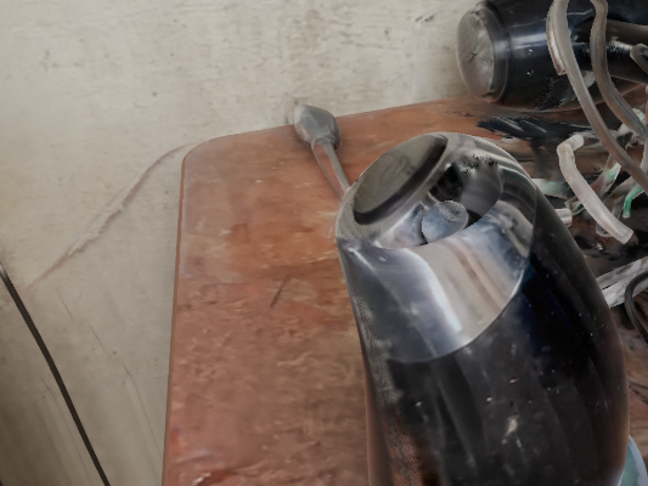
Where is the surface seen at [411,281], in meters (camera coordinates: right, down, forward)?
(0.026, 0.011, 0.263)

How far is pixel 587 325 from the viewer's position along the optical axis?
28.0 centimetres

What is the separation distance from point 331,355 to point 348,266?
0.633 ft

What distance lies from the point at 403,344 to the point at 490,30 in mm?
362

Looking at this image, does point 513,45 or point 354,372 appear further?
point 513,45

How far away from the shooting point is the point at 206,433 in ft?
1.37

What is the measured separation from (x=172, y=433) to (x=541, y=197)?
0.22 m

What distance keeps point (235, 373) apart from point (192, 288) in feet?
0.28

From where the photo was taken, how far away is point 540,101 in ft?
1.96

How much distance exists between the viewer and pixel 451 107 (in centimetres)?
66.4

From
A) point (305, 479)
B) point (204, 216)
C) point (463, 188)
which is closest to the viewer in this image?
point (463, 188)

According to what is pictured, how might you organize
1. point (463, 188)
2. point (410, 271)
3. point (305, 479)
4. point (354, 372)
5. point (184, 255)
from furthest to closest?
1. point (184, 255)
2. point (354, 372)
3. point (305, 479)
4. point (463, 188)
5. point (410, 271)

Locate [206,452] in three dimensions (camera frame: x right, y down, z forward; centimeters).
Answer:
(-5.4, 9.7, 40.7)

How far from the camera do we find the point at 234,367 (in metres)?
0.45

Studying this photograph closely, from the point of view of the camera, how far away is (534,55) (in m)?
0.57

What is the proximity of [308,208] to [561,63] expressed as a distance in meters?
0.26

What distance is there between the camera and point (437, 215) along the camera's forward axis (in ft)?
0.94

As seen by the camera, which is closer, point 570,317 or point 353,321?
point 570,317

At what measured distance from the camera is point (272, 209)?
1.891ft

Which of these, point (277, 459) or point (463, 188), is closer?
point (463, 188)

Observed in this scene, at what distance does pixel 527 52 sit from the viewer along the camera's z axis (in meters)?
0.57

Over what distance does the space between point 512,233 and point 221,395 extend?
0.21 m

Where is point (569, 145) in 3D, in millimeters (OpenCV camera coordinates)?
(139, -55, 494)
